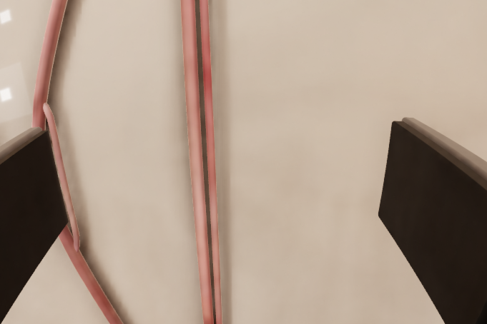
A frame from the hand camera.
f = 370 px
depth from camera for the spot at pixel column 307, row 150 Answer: 13.4 centimeters.
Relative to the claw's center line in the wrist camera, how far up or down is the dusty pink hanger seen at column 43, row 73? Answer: Up by 2.4 centimeters.
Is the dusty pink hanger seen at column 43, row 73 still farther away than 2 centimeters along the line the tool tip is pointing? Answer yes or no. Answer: Yes.
